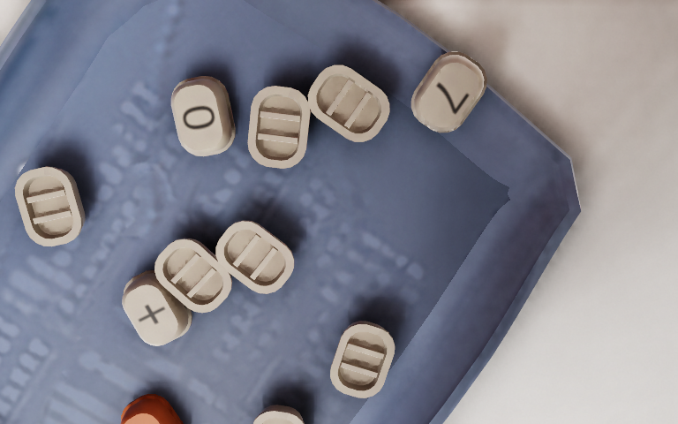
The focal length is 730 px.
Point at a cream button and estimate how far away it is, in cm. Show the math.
Pixel: (179, 267)
Endpoints: (166, 247), (221, 302)
Size in pixels = √((221 − 166)² + (302 − 247)²) = 78 px
Physical size ≈ 1.2 cm
Depth = focal length × physical size ÷ size in pixels = 730 × 1.2 ÷ 78 = 11.2 cm
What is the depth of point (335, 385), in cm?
11.1
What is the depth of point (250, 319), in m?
0.114
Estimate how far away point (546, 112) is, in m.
0.110
